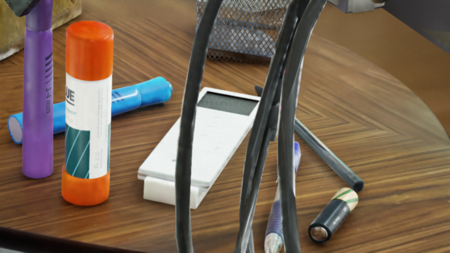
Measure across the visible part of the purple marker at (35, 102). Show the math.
True size ≈ 1.8 cm
Edge pixels: (22, 102), (53, 102)
Size in the image = 53 - 22 = 31 px
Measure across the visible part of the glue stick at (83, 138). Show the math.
True size ≈ 2.6 cm
Edge pixels: (65, 138), (110, 139)
Size in the image = √((110 - 65)² + (139 - 138)²) = 45 px
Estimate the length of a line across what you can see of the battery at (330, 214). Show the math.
True size ≈ 1.4 cm
Edge pixels: (323, 208), (342, 223)
Size in the image = √((342 - 323)² + (223 - 208)²) = 24 px
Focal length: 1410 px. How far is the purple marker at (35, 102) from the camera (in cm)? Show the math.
Depth = focal length × true size / size in the image = 1410 × 1.8 / 31 = 81.9 cm
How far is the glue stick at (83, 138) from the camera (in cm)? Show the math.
Depth = focal length × true size / size in the image = 1410 × 2.6 / 45 = 81.5 cm
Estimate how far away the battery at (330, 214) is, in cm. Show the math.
Depth = focal length × true size / size in the image = 1410 × 1.4 / 24 = 82.2 cm
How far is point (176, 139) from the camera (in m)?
0.861
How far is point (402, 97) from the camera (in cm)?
97.9
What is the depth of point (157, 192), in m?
0.819
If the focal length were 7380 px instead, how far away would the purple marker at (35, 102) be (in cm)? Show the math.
Depth = focal length × true size / size in the image = 7380 × 1.8 / 31 = 428.5 cm
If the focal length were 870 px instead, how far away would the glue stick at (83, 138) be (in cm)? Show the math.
Depth = focal length × true size / size in the image = 870 × 2.6 / 45 = 50.3 cm
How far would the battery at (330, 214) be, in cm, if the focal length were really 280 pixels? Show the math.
Depth = focal length × true size / size in the image = 280 × 1.4 / 24 = 16.3 cm
